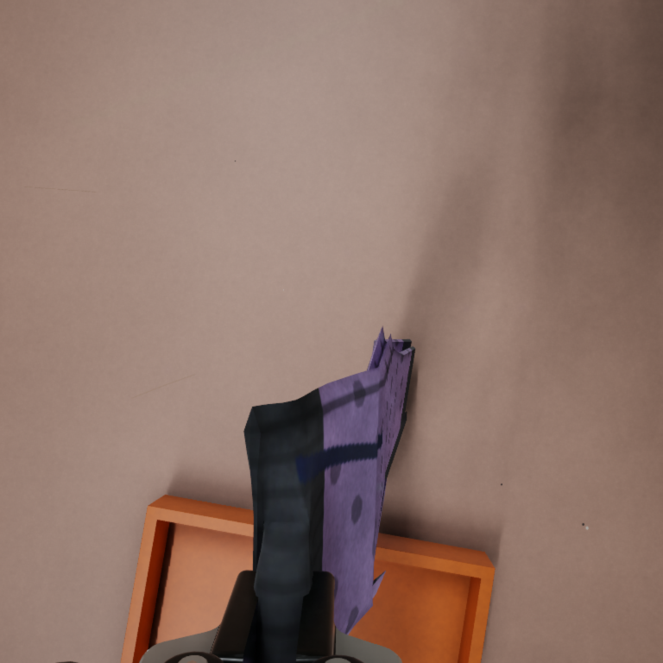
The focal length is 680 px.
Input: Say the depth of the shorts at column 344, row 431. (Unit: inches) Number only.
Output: 7.8
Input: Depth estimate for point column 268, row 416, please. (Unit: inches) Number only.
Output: 6.1
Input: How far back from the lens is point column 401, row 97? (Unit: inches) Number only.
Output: 19.7
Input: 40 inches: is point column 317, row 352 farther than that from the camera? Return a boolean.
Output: false
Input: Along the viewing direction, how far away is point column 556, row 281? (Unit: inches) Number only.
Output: 19.2
